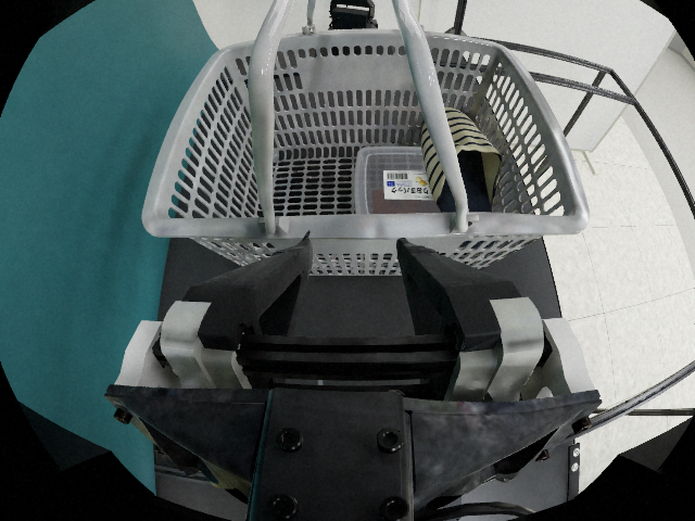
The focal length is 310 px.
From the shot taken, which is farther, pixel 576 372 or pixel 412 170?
pixel 412 170

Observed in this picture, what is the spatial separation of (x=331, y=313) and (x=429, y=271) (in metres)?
0.374

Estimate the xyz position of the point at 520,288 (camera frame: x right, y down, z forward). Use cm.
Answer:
(29.1, 4.7, 46.5)

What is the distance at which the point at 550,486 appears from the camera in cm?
33.7

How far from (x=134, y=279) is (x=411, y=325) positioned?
456 mm

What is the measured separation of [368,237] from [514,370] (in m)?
0.176

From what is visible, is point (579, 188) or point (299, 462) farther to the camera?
point (579, 188)

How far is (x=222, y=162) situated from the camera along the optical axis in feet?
1.324

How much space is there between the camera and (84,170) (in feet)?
1.051

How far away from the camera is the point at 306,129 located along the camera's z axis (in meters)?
0.524

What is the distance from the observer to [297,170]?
572 mm

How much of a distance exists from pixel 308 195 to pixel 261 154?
379mm

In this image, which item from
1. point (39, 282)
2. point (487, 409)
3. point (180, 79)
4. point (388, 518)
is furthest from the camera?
point (180, 79)

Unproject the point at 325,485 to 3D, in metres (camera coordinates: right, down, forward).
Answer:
(-0.004, 0.036, 0.041)

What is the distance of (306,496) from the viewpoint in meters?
0.039

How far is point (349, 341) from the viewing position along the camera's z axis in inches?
3.53

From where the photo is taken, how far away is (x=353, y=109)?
48.4cm
